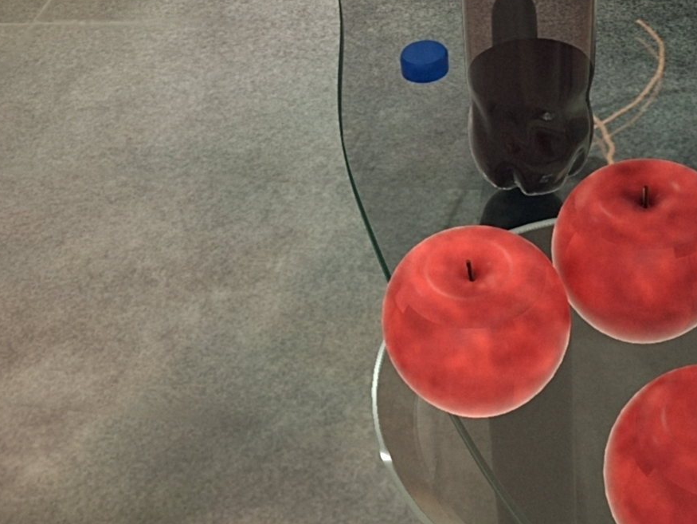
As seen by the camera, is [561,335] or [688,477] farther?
[561,335]

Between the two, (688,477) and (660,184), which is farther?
(660,184)

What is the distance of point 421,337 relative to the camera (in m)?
0.397

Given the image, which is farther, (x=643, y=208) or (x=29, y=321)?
(x=29, y=321)

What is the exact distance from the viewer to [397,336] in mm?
407

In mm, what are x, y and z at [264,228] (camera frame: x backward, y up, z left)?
(-1151, 37, 93)

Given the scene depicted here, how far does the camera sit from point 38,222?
1.210 meters

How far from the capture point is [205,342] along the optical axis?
1.038 m

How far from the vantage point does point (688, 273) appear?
0.408 m

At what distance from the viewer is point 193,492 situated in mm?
910

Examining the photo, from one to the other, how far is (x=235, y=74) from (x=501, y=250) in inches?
40.43

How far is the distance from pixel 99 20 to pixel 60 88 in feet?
0.571

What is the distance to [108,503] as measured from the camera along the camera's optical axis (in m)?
0.912

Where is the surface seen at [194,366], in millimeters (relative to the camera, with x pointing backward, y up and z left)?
(-1016, -103, 151)

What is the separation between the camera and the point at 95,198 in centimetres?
122.9

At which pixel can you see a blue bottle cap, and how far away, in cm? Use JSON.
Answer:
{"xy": [431, 66], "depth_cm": 62.6}

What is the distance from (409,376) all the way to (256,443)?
1.811ft

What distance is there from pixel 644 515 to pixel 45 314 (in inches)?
34.04

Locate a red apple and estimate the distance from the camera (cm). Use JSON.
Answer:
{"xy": [673, 272], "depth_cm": 40.7}
